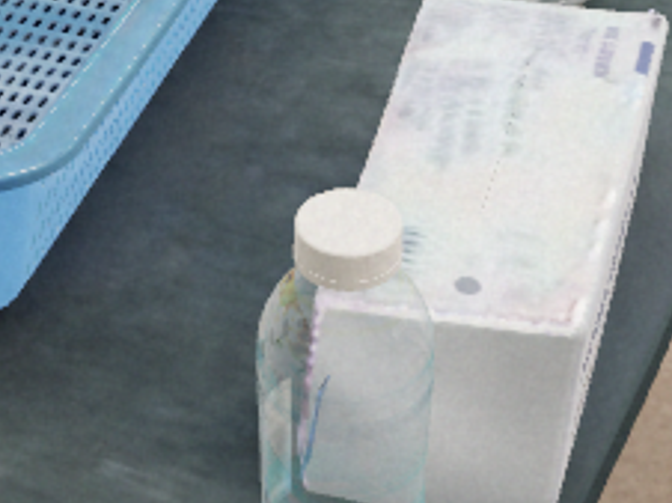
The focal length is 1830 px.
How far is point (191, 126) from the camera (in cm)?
81.3
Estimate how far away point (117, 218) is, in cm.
76.4
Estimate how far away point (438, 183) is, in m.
0.64
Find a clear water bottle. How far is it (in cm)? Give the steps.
Location: (367, 471)
Edges: (262, 453), (428, 453)
Size in pixels = 428 − 262 = 166 px
Actual size ≈ 5.0 cm
Distance = focal length × actual size / size in pixels = 1830 × 5.0 / 166 = 55.1 cm
